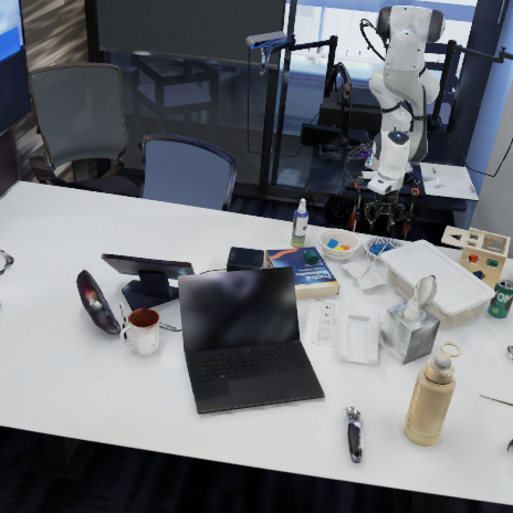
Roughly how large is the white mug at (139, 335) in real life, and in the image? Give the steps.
True size: about 12.9 cm
Opposite edges: (139, 308), (139, 354)
Size in pixels = 354 - 308 = 46 px
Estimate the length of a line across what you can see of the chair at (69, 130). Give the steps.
True size: about 42.4 cm
Opposite edges: (36, 130), (125, 130)
Size in pixels = 125 - 36 = 89 px
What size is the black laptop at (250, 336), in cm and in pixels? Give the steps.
True size: about 34.3 cm
Opposite edges: (183, 345), (299, 330)
Size in pixels = sqrt((299 - 183)^2 + (345 - 330)^2) = 117 px
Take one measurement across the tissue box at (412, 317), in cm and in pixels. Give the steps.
True size: about 25.5 cm
Opposite edges: (401, 363), (422, 278)
Size in pixels = sqrt((422 - 401)^2 + (363 - 278)^2) = 88 px
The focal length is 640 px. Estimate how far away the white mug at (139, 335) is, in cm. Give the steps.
Depth = focal length * true size / size in pixels = 640 * 12.9 / 46 = 179.5 cm
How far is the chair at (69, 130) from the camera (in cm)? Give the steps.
Depth = focal length * true size / size in pixels = 640 * 42.4 / 89 = 304.9 cm
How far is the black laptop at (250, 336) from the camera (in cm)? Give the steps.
Depth = focal length * true size / size in pixels = 640 * 34.3 / 117 = 187.6 cm
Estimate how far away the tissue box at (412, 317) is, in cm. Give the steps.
Depth = focal length * true size / size in pixels = 640 * 25.5 / 88 = 185.5 cm
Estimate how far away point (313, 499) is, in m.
2.317
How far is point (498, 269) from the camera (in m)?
2.145
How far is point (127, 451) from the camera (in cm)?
244.2
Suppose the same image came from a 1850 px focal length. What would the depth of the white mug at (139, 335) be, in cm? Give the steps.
Depth = focal length * true size / size in pixels = 1850 * 12.9 / 46 = 518.8 cm
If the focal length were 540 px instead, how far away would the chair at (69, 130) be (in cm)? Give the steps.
Depth = focal length * true size / size in pixels = 540 * 42.4 / 89 = 257.3 cm
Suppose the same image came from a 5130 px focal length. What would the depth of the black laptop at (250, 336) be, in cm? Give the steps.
Depth = focal length * true size / size in pixels = 5130 * 34.3 / 117 = 1503.9 cm
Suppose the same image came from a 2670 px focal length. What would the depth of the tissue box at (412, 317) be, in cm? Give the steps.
Depth = focal length * true size / size in pixels = 2670 * 25.5 / 88 = 773.7 cm
